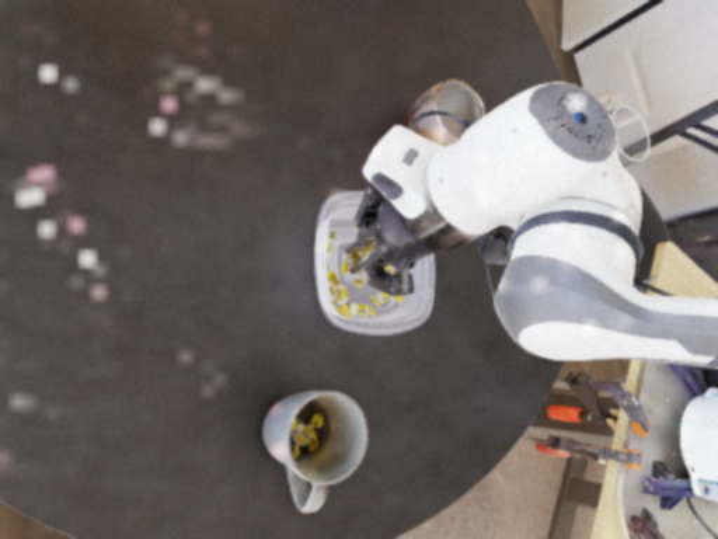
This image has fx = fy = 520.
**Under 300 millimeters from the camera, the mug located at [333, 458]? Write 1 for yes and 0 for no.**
0

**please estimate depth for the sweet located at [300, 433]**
574 millimeters

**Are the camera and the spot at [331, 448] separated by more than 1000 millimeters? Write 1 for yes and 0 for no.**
0

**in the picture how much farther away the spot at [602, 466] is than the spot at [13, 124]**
1433 millimeters

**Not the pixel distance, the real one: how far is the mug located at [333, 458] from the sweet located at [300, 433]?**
44 millimeters

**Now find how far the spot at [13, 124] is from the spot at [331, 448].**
470 millimeters

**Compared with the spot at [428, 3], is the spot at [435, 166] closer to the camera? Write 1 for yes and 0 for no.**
1

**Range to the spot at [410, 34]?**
799 millimeters

